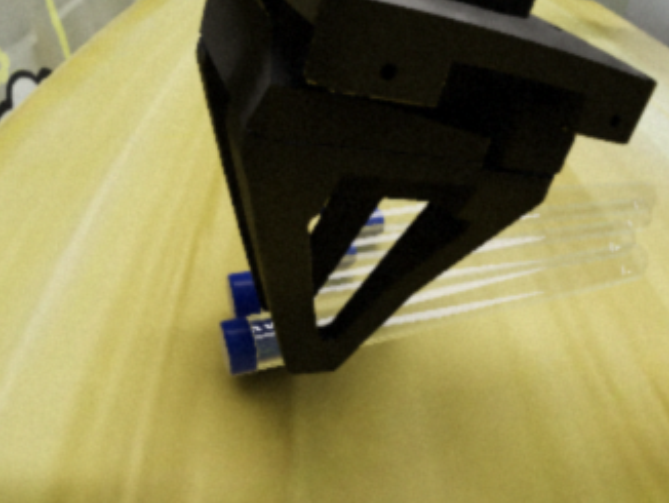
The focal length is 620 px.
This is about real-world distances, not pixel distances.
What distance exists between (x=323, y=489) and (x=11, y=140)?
264 millimetres

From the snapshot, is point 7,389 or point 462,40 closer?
point 462,40

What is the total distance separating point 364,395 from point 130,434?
0.219ft

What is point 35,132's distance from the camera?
1.022 ft

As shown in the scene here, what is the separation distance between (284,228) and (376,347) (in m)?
0.084

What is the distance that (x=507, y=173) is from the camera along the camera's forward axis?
0.386ft

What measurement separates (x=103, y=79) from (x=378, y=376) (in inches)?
11.92

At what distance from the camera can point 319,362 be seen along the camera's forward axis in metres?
0.159

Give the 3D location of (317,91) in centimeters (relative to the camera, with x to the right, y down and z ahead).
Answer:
(-0.3, -2.5, 9.6)

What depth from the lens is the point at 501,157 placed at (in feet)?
0.375

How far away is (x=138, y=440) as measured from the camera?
154 millimetres

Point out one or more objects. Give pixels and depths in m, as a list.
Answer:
- clear test tube [456, 292]: 0.188 m

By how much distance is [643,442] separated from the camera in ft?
0.516

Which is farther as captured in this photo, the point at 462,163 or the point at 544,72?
the point at 462,163

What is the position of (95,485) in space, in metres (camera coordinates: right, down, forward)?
(-0.063, 0.057, 0.142)

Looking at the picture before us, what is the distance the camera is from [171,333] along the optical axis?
0.620 ft

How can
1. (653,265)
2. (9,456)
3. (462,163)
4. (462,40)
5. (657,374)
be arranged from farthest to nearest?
(653,265), (657,374), (9,456), (462,163), (462,40)

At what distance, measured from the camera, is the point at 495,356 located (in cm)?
18.7
